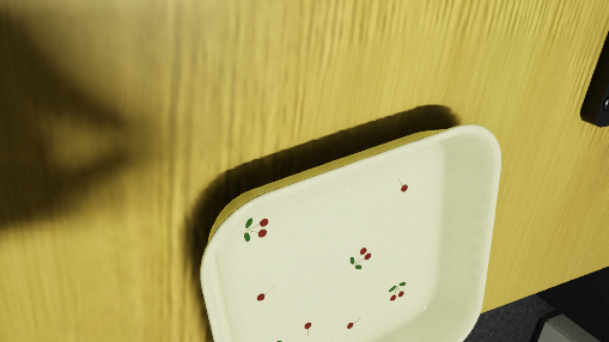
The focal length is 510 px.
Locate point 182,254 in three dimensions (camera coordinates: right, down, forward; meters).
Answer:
(-0.050, 0.034, 0.207)

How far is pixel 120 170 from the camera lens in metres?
0.178

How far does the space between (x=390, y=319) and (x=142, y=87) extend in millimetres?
199

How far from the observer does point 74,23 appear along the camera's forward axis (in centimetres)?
15.1

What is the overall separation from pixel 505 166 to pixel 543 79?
51 mm

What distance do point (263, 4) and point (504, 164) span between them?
0.178 metres

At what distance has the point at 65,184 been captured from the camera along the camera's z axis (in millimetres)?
171

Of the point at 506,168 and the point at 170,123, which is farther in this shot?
the point at 506,168

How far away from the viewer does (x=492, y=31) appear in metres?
0.240

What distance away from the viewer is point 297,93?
0.201 meters

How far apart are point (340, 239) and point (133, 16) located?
0.139 m

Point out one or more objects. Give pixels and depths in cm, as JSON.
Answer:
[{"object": "white square plate", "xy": [309, 275], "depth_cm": 24.6}]

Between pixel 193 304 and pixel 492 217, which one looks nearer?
pixel 193 304

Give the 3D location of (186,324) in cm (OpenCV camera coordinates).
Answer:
(-5.2, 6.8, 22.5)

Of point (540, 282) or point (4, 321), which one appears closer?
point (4, 321)

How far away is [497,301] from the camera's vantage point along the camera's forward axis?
357 mm

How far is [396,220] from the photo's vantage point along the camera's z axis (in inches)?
10.24

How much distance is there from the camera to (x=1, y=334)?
0.183 m
